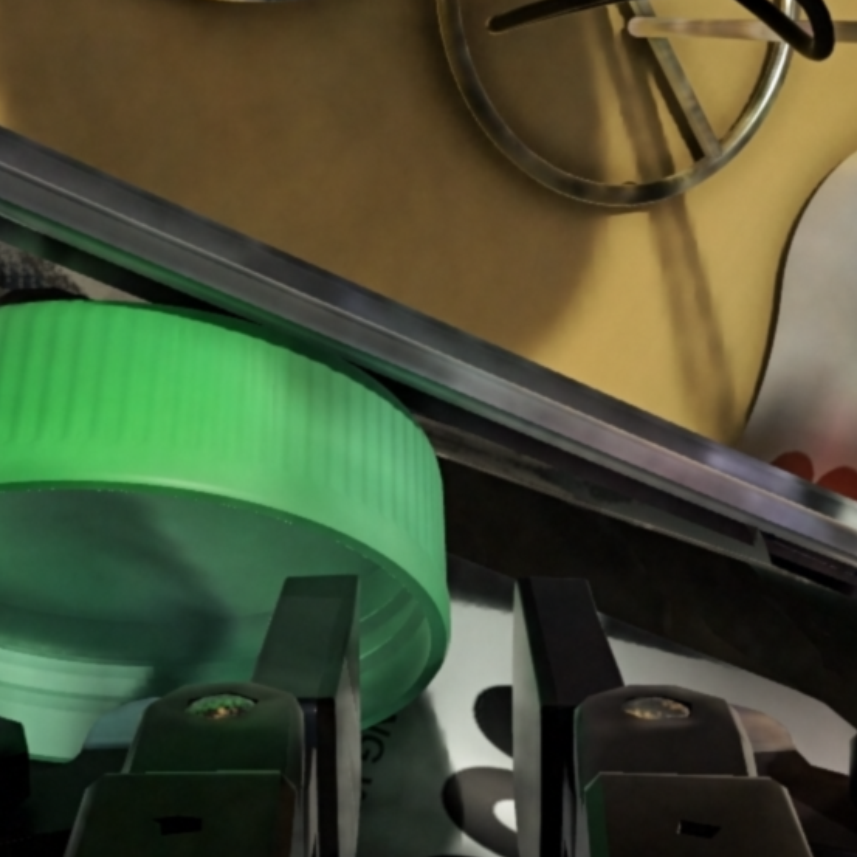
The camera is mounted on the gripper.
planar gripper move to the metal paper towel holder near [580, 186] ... 4.3 centimeters right and 1.6 centimeters up
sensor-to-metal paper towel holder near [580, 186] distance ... 58.3 centimeters
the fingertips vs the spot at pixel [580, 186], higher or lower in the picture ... lower
